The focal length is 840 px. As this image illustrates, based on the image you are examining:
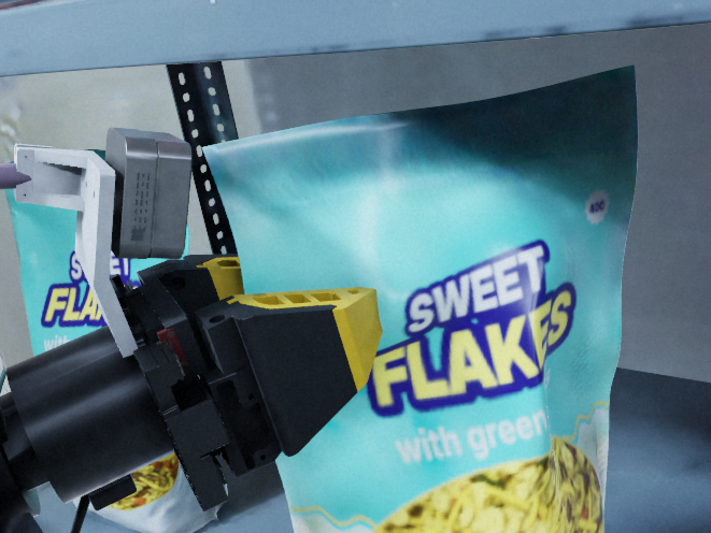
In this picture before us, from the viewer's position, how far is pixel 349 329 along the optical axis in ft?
1.010

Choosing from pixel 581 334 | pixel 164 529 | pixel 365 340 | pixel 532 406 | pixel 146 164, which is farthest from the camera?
pixel 164 529

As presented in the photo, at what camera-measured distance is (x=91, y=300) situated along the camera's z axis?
58.0 cm

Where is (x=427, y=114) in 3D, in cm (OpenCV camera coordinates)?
(2.9, -6.1, 34.4)

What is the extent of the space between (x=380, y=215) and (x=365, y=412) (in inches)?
3.30

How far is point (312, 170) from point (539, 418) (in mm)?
137

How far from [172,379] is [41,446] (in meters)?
0.055

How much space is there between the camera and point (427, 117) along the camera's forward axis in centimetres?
34.4

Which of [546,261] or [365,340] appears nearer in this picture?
[365,340]

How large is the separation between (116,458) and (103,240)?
83 mm

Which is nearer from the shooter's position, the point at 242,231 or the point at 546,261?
the point at 242,231

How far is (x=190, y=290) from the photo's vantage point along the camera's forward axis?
1.122 ft

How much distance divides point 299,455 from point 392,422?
0.042 meters

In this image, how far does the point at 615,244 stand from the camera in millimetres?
394

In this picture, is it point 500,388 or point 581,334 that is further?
point 581,334

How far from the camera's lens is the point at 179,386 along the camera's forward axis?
11.67 inches

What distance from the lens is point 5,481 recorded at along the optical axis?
28.1cm

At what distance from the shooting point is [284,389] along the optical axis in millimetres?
301

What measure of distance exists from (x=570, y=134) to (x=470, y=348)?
104 millimetres

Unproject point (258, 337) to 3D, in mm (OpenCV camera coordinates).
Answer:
(-34, 25, 291)

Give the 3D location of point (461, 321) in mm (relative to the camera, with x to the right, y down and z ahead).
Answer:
(43, 23, 350)

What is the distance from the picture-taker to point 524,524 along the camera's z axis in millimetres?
355

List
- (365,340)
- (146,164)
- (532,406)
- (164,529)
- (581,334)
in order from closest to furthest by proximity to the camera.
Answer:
(146,164) < (365,340) < (532,406) < (581,334) < (164,529)
